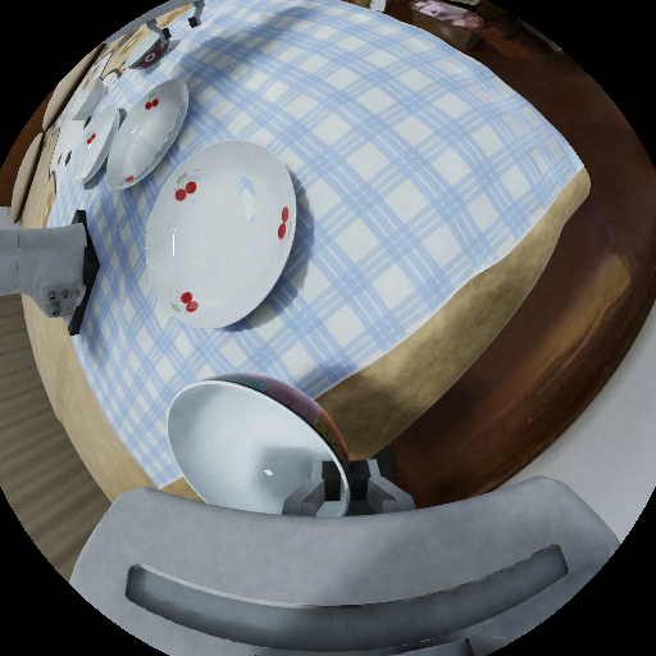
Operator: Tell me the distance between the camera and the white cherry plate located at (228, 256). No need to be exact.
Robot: 23 cm.
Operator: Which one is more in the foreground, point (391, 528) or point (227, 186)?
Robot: Point (391, 528).
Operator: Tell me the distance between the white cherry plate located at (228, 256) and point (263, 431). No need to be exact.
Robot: 17 cm.
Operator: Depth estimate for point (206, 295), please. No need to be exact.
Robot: 24 cm.
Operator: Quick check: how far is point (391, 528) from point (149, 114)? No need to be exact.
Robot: 55 cm.
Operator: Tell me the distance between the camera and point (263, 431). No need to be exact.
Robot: 16 cm.
